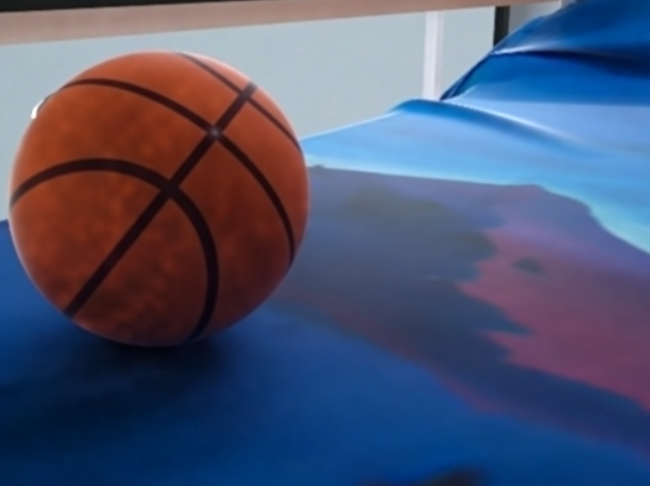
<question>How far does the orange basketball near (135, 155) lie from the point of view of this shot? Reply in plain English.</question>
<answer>7 inches.</answer>
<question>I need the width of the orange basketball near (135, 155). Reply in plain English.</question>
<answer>Around 2 inches, I'd say.</answer>
